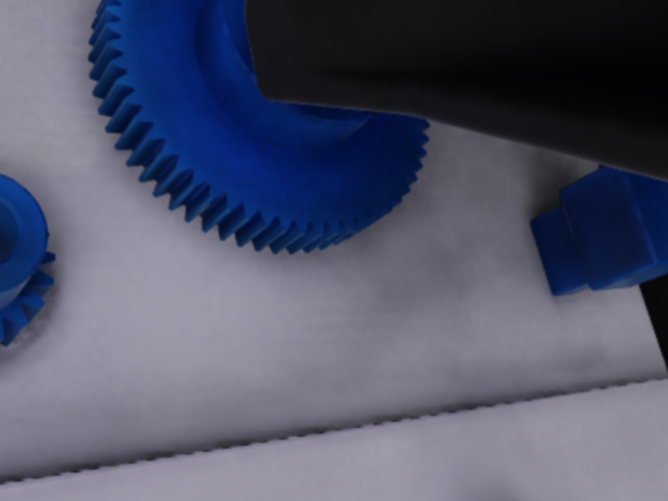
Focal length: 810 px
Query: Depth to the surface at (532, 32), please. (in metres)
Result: In this image, the depth of the surface at (532, 32) is roughly 0.069 m.
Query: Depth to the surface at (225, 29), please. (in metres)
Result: In this image, the depth of the surface at (225, 29) is roughly 0.121 m.
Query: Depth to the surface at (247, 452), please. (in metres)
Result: In this image, the depth of the surface at (247, 452) is roughly 0.106 m.
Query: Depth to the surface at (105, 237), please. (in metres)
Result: In this image, the depth of the surface at (105, 237) is roughly 0.120 m.
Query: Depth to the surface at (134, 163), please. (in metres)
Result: In this image, the depth of the surface at (134, 163) is roughly 0.126 m.
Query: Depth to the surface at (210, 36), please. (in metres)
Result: In this image, the depth of the surface at (210, 36) is roughly 0.124 m.
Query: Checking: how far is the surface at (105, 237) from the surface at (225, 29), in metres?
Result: The segment joining the surface at (105, 237) and the surface at (225, 29) has a length of 0.036 m.
